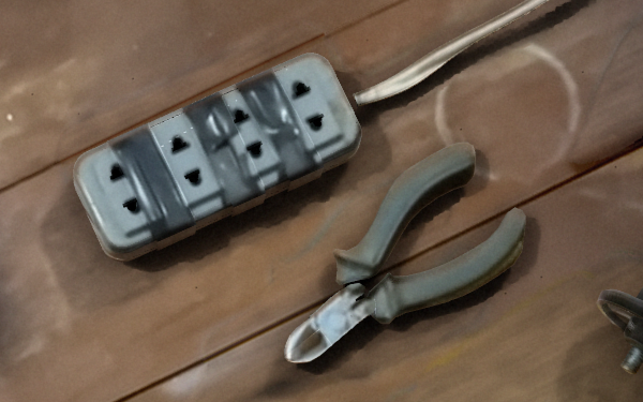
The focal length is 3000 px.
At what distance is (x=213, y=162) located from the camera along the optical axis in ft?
4.361

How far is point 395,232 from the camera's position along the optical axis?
134.4 cm

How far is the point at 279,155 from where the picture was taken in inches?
52.42

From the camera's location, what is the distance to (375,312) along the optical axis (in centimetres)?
133.8

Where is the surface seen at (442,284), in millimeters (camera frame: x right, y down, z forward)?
(54, 37, 1340)

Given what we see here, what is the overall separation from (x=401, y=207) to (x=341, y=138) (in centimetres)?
4.2

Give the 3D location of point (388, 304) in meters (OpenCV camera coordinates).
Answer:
(0.030, 0.046, 1.336)

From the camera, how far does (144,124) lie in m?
1.332

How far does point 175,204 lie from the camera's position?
1.325 m

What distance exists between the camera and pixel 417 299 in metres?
1.338

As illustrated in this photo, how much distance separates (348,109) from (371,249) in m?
0.063

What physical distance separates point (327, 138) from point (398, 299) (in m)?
0.078

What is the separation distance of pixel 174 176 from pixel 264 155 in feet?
0.135

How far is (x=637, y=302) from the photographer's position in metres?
1.310

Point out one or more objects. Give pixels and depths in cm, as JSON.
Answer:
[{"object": "white power cord", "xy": [413, 75], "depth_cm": 136.0}, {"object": "side cutters", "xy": [297, 347], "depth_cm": 133.2}, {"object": "grey power strip", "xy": [258, 128], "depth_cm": 133.4}]
